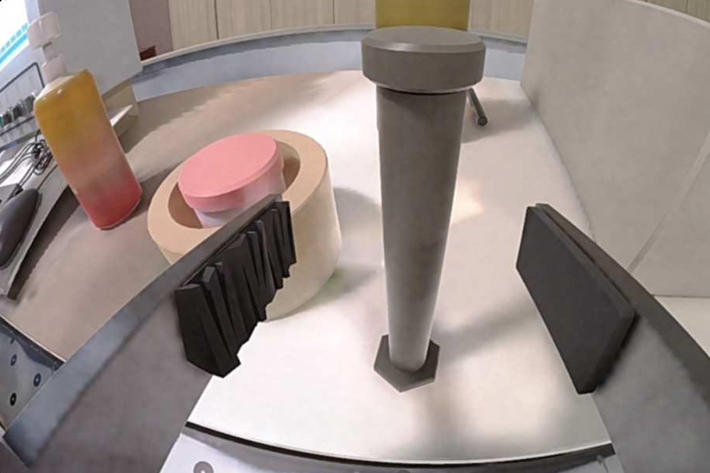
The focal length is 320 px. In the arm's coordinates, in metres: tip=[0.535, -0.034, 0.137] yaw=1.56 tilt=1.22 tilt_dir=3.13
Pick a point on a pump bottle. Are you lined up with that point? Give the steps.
Pump bottle: at (109, 183)
Spot straight below the gripper: (402, 358)
Offset right in the image ≈ -0.256 m
Offset up in the image ≈ 0.096 m
Image right, in the arm's axes = (cos(yaw), sin(yaw)) = (cos(1.56), sin(1.56)) = (0.011, 1.000)
Image up, in the arm's axes = (-sin(yaw), cos(yaw)) = (-1.000, 0.011)
Move = offset right · image right + offset up · image up = -0.256 · (0.011, 1.000) + 0.096 · (-1.000, 0.011) = (-0.099, -0.255) m
Target = tip + move = (0.535, -0.034) + (-0.099, -0.255) = (0.436, -0.289) m
Length of the move = √((-0.099)² + (-0.255)²) = 0.274 m
Lined up (within 0.02 m)? 0.274 ≥ 0.02, so no
